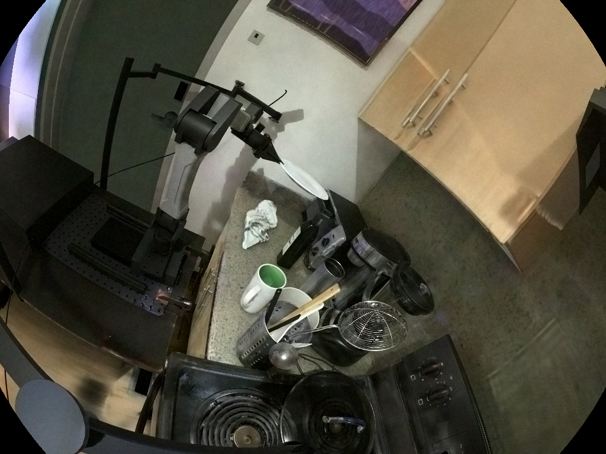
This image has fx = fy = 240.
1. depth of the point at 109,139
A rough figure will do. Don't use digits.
sixty centimetres
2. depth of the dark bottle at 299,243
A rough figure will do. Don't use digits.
eighty centimetres
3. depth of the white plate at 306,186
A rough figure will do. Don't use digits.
eighty-three centimetres
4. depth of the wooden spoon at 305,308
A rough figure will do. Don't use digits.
fifty centimetres
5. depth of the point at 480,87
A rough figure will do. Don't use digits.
forty-one centimetres
